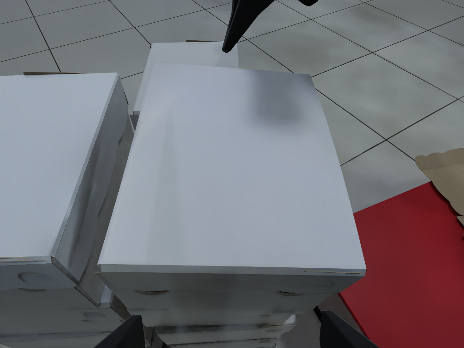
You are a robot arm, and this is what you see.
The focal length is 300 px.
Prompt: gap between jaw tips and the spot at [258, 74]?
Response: 158 millimeters

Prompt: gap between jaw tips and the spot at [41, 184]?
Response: 115 millimeters

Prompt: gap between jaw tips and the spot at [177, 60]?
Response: 320 millimeters

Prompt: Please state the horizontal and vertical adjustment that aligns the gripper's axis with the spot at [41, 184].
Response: 94 millimeters to the left; 31 millimeters up

